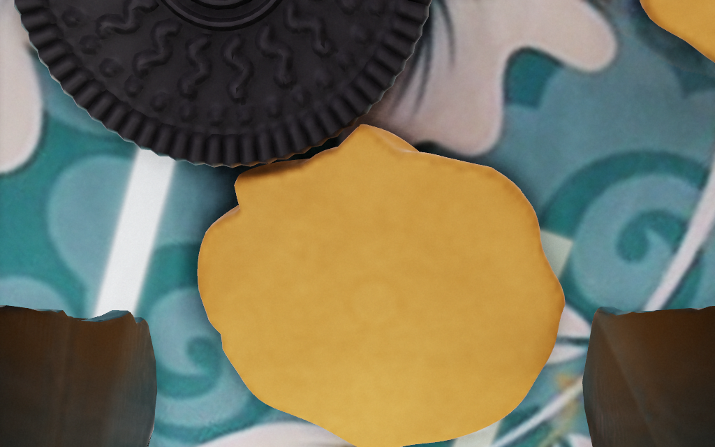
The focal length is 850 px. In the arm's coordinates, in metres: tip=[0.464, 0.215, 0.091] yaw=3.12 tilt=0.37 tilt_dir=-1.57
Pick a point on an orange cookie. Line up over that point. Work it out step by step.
Orange cookie: pixel (420, 291)
Where the gripper would land: (358, 276)
Gap right in the image ~ 0.007 m
Gap up in the image ~ -0.002 m
Image right, in the arm's axes = (cos(yaw), sin(yaw)) = (cos(3.12), sin(3.12)) = (-1.000, 0.022)
Image up, in the arm's axes = (-sin(yaw), cos(yaw)) = (-0.022, -1.000)
Move = gap right * image right + gap up * image up = 0.007 * (-1.000, 0.022) + (-0.002) * (-0.022, -1.000) = (-0.007, 0.002) m
Goal = tip + move = (0.464, 0.215) + (-0.007, 0.002) = (0.457, 0.217) m
Distance to move = sqrt((-0.007)**2 + 0.002**2) = 0.007 m
Lined up before the move (within 0.02 m)? 0.007 < 0.02, so yes
